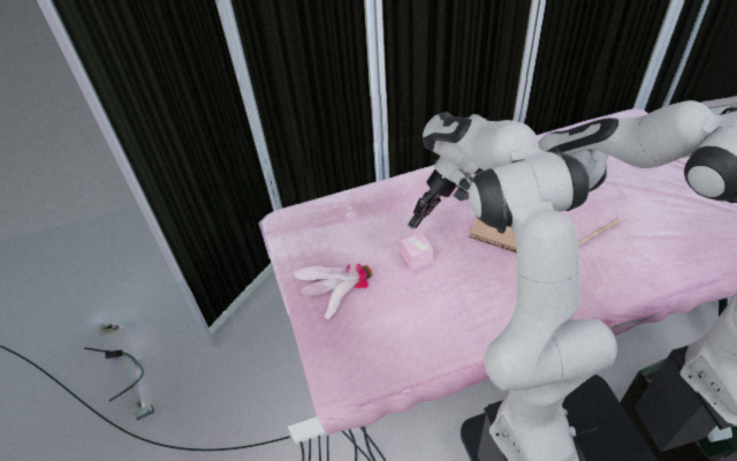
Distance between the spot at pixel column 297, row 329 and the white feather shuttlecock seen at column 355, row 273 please 0.22 m
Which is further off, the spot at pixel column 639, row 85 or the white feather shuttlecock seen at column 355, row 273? The spot at pixel column 639, row 85
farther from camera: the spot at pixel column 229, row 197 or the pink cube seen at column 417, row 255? The spot at pixel column 229, row 197
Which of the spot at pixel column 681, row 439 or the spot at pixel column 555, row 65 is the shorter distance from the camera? The spot at pixel column 681, row 439
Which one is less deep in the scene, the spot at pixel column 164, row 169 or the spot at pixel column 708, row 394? The spot at pixel column 708, row 394
